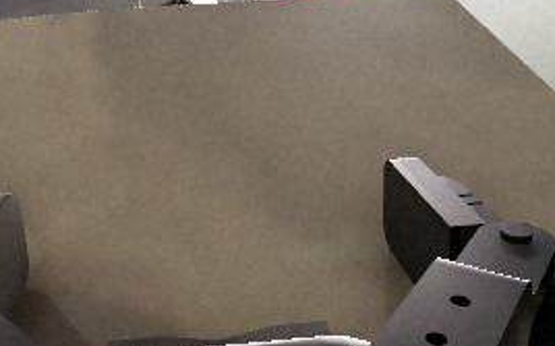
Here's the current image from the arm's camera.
**Question:** Which is closest to the camera between point (220, 241) and point (361, 158)?
**Answer:** Point (220, 241) is nearer the lens.

**Question:** What's the camera's distance to point (419, 322)? Report lengths in cm.
**Answer:** 8.0 cm or so.

**Question:** camera to point (220, 214) longer than camera to point (338, 3)?
**Answer:** No.

